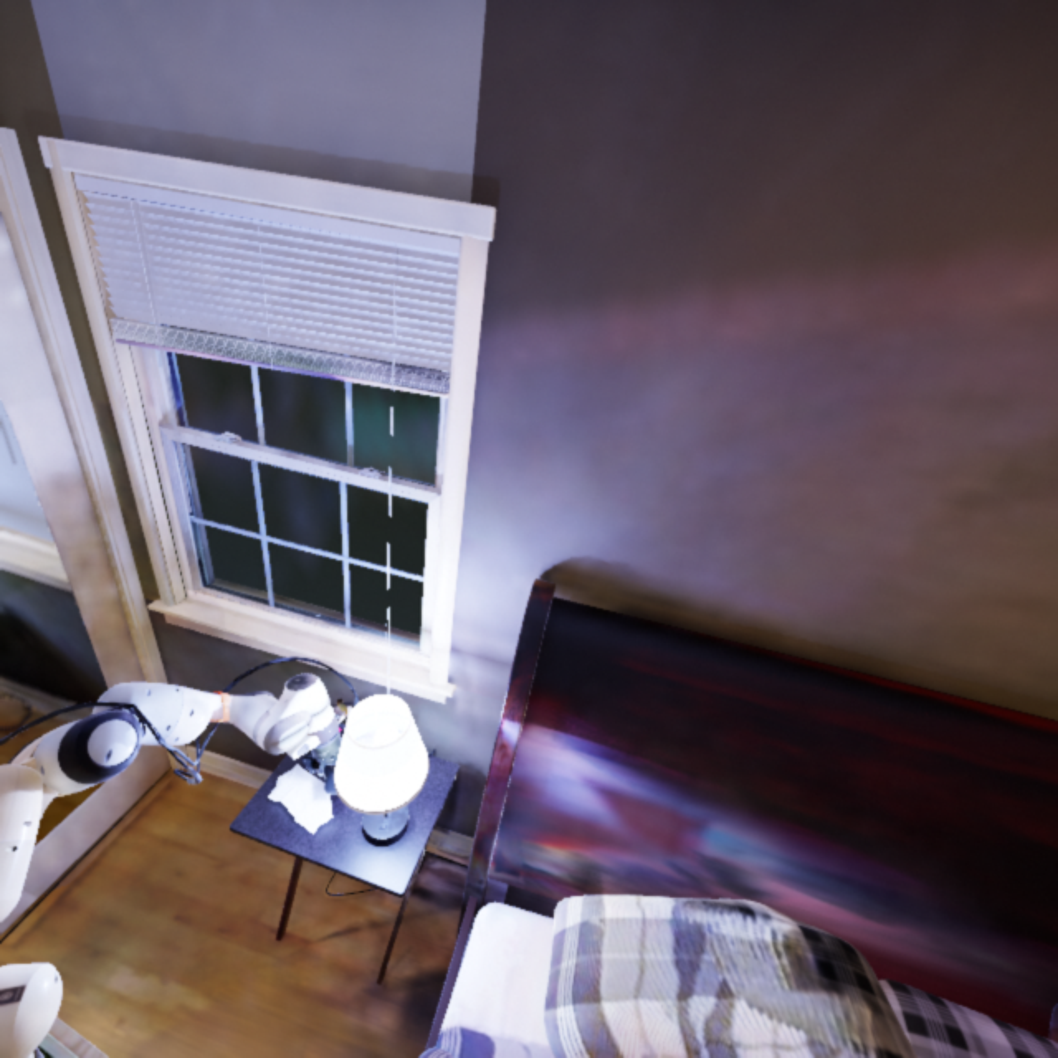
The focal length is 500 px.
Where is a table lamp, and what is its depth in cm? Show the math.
Location: (379, 791)
Opposite edges: (337, 758), (426, 781)
Apparent size = sqrt((426 - 337)^2 + (781 - 758)^2) = 92 px
Actual size: about 21.0 cm
Distance from the camera = focal length * actual size / apparent size = 500 * 21.0 / 92 = 114.1 cm
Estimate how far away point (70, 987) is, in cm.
143.4
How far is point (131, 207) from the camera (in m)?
1.091
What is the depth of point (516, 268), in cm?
96.8
